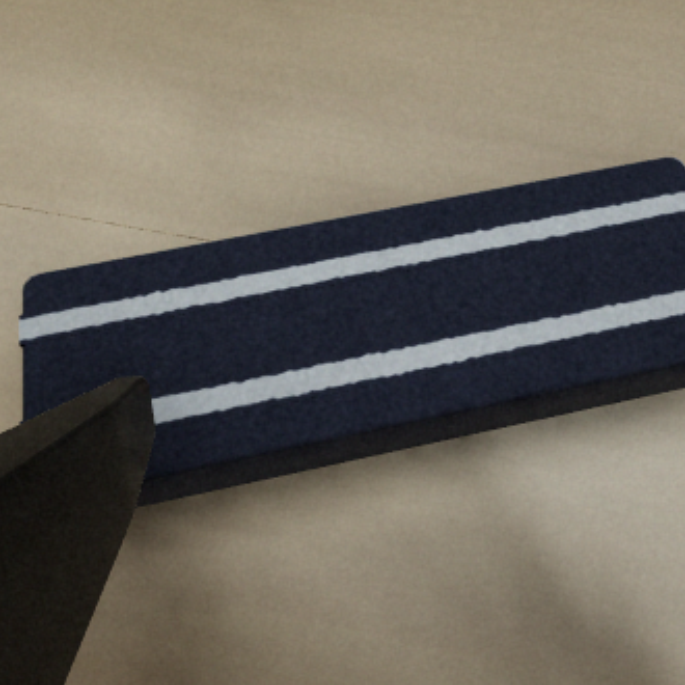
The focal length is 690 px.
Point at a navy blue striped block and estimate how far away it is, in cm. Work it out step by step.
Pixel: (401, 310)
Endpoints: (359, 213), (403, 450)
Span in the image = √((403 − 359)² + (450 − 213)²) = 241 px
Real span ≈ 5.6 cm
Depth = focal length × real span / span in the image = 690 × 5.6 / 241 = 16.0 cm
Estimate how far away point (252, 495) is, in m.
0.167
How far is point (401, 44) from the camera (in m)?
0.223
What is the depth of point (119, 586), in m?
0.158
